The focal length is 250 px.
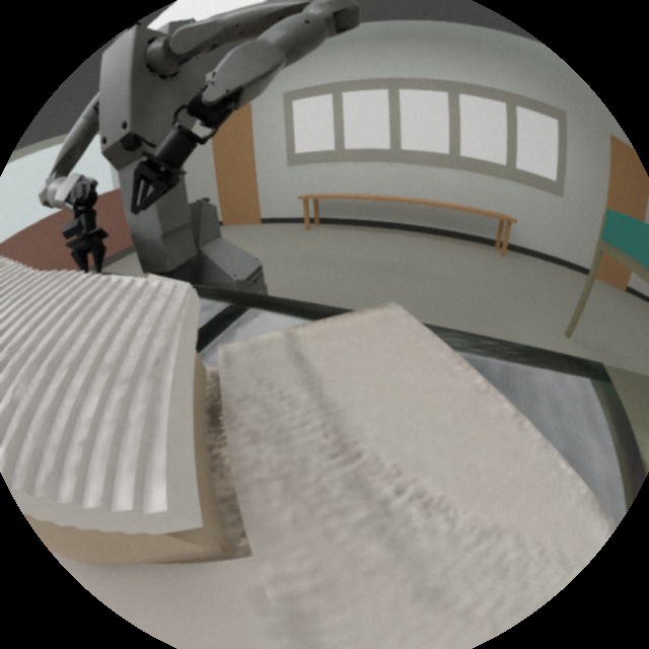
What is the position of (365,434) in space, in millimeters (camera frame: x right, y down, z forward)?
(20, 52, 108)

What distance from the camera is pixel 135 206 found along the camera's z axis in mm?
292

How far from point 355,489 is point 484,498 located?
0.191ft

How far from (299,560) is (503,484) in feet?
0.30

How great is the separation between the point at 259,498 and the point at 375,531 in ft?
0.16

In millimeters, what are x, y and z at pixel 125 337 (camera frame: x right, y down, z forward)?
(-66, 4, 63)

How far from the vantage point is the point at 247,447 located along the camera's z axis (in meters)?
0.10

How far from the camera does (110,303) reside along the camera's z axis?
2.92 inches

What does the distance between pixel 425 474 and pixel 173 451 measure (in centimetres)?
9.7

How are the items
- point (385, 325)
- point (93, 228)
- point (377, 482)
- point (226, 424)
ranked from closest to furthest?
1. point (377, 482)
2. point (226, 424)
3. point (385, 325)
4. point (93, 228)

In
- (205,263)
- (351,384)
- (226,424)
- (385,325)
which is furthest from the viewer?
(205,263)

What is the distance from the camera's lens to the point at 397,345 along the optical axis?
0.16 m

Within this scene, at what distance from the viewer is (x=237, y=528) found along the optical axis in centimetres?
8.1

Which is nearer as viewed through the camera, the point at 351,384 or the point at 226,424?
the point at 226,424

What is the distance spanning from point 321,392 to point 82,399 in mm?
112

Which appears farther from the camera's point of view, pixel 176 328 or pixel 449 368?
pixel 449 368

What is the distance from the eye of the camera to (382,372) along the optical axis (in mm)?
141

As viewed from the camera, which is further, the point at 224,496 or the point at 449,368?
the point at 449,368

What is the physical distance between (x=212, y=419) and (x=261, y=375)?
1.70 inches

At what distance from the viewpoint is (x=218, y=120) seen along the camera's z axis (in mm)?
272

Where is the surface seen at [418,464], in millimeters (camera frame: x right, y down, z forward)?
(42, 62, 91)

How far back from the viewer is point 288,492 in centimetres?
8.5

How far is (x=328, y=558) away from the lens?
61mm
